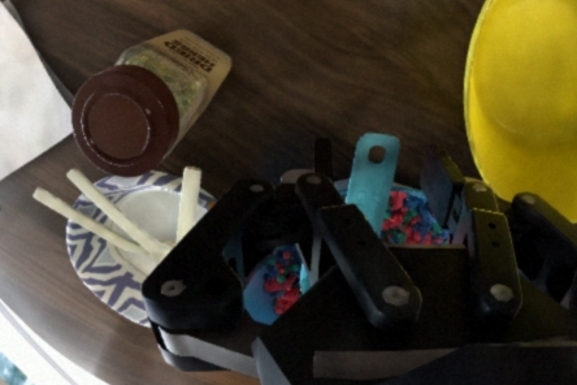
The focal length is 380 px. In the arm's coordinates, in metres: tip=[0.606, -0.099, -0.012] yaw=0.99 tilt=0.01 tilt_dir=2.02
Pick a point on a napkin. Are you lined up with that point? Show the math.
Napkin: at (20, 91)
Going straight down, the gripper lands at: (356, 109)
Offset right in the picture: about -0.243 m
Offset up in the picture: about 0.021 m
Picture right, in the arm's axes = (cos(yaw), sin(yaw)) = (cos(0.99), sin(0.99)) = (0.549, 0.836)
Picture up, in the arm's axes = (-sin(yaw), cos(yaw)) = (-0.836, 0.549)
Move = offset right * picture right + offset up * picture up = -0.243 * (0.549, 0.836) + 0.021 * (-0.836, 0.549) = (-0.151, -0.192) m
Target = tip + move = (0.606, -0.099) + (-0.151, -0.192) = (0.455, -0.291) m
Length of the move = sqrt((-0.151)^2 + (-0.192)^2) = 0.244 m
Lined up (within 0.02 m)? 0.244 >= 0.02, so no
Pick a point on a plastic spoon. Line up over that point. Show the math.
Plastic spoon: at (118, 217)
Going straight down, the gripper lands at: (356, 109)
Offset right in the picture: about -0.157 m
Offset up in the picture: about -0.066 m
Picture right, in the arm's axes = (cos(yaw), sin(yaw)) = (cos(0.99), sin(0.99)) = (0.549, 0.836)
Picture up, in the arm's axes = (-sin(yaw), cos(yaw)) = (-0.836, 0.549)
Move = offset right * picture right + offset up * picture up = -0.157 * (0.549, 0.836) + (-0.066) * (-0.836, 0.549) = (-0.031, -0.167) m
Target = tip + move = (0.606, -0.099) + (-0.031, -0.167) = (0.575, -0.266) m
Length of the move = sqrt((-0.031)^2 + (-0.167)^2) = 0.170 m
Lined up before moving (within 0.02 m)? 0.170 >= 0.02, so no
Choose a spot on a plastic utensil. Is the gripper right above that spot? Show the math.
Plastic utensil: at (113, 234)
Going straight down, the gripper lands at: (356, 109)
Offset right in the picture: about -0.166 m
Offset up in the picture: about -0.082 m
Picture right, in the arm's axes = (cos(yaw), sin(yaw)) = (cos(0.99), sin(0.99)) = (0.549, 0.836)
Picture up, in the arm's axes = (-sin(yaw), cos(yaw)) = (-0.836, 0.549)
Move = offset right * picture right + offset up * picture up = -0.166 * (0.549, 0.836) + (-0.082) * (-0.836, 0.549) = (-0.023, -0.184) m
Target = tip + move = (0.606, -0.099) + (-0.023, -0.184) = (0.583, -0.283) m
Length of the move = sqrt((-0.023)^2 + (-0.184)^2) = 0.185 m
Lined up (within 0.02 m)? 0.185 >= 0.02, so no
